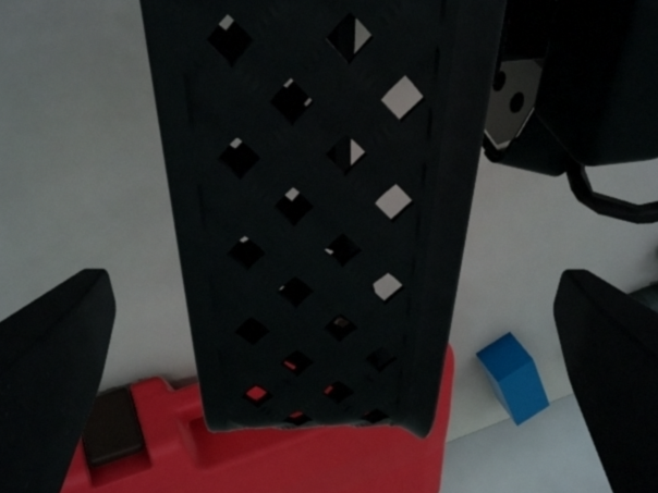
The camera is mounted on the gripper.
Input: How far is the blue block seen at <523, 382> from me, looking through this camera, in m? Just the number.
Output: 0.631
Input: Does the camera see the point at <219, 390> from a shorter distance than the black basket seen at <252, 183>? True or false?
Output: false
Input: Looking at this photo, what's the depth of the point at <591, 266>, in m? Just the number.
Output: 0.629
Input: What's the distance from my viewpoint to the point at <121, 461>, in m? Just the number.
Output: 0.458
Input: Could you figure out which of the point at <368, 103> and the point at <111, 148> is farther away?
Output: point at <111, 148>
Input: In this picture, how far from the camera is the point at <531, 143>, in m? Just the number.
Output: 0.289
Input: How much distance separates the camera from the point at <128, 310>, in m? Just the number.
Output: 0.459
